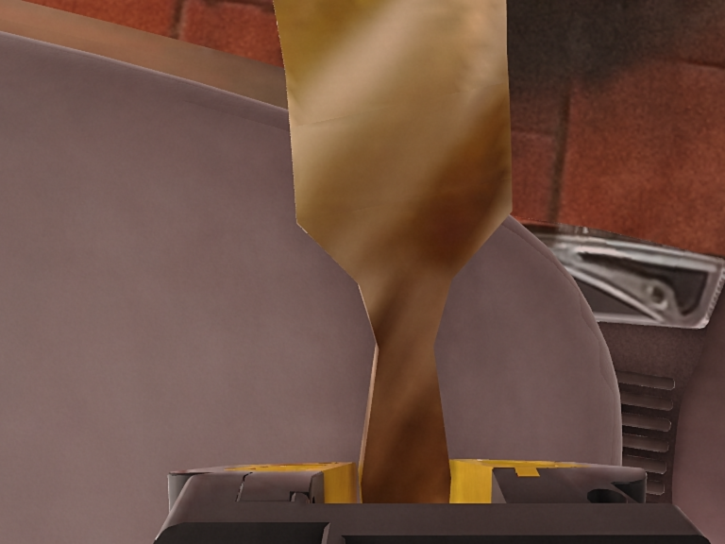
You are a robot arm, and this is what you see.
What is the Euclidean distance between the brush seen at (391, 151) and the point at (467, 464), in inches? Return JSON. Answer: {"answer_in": 2.8}
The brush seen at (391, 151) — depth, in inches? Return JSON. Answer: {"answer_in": 6.1}
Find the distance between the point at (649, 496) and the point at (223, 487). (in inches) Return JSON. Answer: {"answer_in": 25.4}
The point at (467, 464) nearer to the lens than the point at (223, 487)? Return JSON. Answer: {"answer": false}
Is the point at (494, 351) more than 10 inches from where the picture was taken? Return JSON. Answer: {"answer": false}
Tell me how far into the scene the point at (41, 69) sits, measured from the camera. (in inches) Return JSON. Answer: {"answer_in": 9.6}
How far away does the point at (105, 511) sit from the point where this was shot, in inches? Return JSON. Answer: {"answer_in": 8.2}
